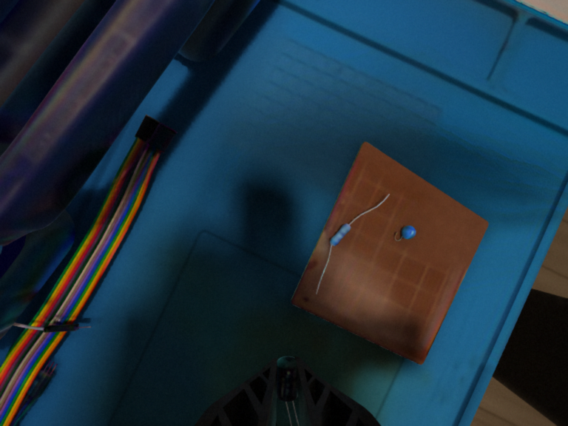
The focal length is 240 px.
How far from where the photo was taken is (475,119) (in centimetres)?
12.1

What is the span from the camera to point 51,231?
0.098 m

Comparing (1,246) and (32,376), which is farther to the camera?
(32,376)

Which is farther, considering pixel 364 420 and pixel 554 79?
pixel 554 79

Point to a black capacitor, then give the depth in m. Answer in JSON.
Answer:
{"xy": [283, 389], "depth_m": 0.089}

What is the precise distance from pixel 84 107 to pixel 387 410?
17.5 centimetres

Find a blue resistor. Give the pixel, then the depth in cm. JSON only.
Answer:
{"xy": [342, 231], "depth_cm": 11.2}

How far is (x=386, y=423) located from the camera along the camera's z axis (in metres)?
0.117

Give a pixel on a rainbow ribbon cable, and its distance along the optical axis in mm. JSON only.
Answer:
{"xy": [87, 254], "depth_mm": 116}

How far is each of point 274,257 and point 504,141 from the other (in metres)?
0.131

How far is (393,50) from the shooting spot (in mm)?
121

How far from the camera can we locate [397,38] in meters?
0.121

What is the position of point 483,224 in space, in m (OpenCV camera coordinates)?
(0.098, 0.006, 0.116)

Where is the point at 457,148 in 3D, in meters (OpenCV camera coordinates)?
(0.089, -0.033, 0.121)

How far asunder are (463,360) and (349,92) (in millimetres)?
146

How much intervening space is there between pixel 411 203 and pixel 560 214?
75 millimetres

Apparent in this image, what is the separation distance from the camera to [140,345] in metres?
0.119

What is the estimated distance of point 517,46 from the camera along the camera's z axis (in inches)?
4.80

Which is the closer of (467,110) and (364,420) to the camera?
(364,420)

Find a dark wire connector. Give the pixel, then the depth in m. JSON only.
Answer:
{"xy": [43, 374], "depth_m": 0.115}

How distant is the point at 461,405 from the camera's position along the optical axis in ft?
0.383
